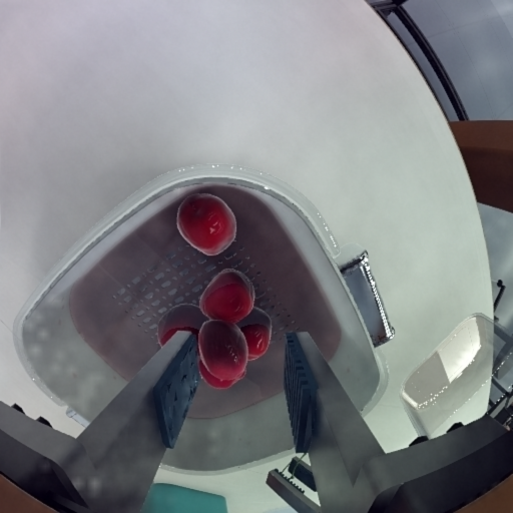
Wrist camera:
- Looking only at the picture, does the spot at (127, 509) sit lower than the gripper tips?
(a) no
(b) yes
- (b)
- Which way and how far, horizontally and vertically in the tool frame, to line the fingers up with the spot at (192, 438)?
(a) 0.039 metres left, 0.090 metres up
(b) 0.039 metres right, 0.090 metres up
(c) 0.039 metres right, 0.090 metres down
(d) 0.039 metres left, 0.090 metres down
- (d)
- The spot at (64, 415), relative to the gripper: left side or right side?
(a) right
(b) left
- (b)
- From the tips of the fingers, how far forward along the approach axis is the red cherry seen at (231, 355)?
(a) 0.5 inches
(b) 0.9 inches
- (a)
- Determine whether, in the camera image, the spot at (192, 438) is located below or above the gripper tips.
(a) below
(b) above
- (a)
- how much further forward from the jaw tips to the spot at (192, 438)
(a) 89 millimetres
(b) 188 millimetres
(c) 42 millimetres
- (c)
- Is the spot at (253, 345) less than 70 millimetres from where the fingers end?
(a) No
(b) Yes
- (b)
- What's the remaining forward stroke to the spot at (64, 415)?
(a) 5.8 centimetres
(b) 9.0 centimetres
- (b)
